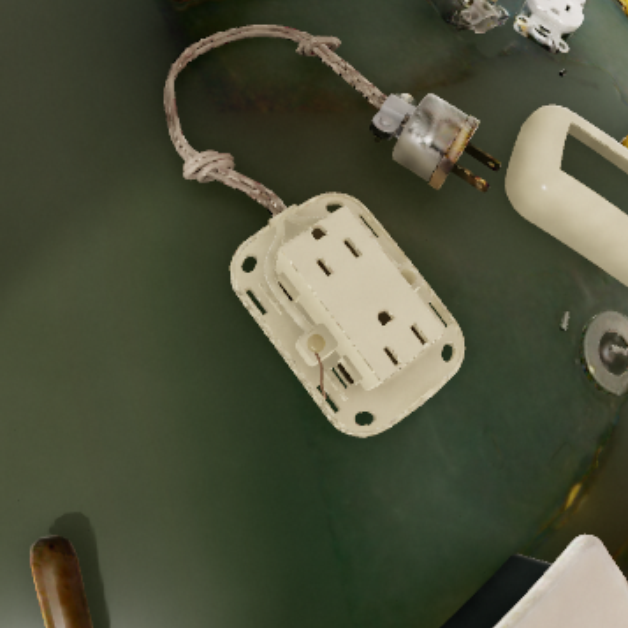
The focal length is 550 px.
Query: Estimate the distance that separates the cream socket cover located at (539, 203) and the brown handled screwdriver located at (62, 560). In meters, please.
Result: ~0.237 meters.
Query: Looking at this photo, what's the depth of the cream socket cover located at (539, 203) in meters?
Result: ~0.225 meters.
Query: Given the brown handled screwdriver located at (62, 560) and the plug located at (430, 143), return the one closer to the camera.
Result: The brown handled screwdriver.
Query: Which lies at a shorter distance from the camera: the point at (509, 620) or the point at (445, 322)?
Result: The point at (509, 620).
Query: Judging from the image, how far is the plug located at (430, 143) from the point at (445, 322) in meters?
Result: ~0.071 meters.
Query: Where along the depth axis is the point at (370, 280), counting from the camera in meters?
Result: ~0.190 meters.
